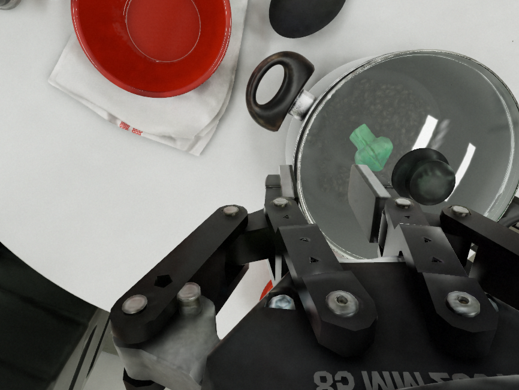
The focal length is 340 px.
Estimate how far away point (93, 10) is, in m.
0.363
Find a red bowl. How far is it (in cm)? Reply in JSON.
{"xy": [174, 44], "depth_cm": 40.6}
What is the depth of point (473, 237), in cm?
11.0
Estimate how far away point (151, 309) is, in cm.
7.9
